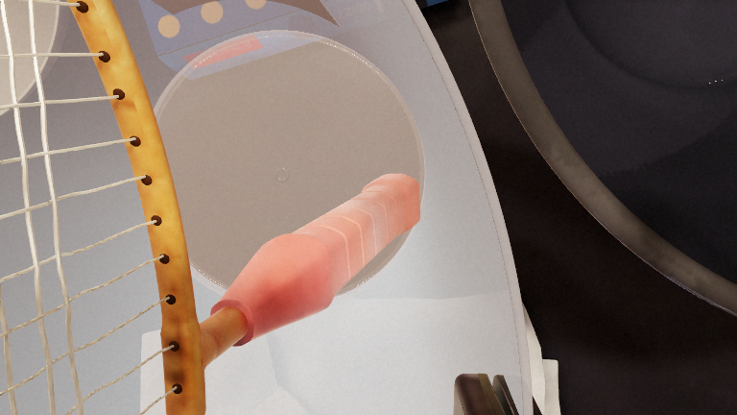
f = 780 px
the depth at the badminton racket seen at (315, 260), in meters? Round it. 0.24
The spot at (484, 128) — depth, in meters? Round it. 0.48
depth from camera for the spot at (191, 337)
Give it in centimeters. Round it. 17
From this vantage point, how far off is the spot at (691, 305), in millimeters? 490
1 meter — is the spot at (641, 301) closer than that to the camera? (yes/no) yes
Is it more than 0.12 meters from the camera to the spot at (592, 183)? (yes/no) yes
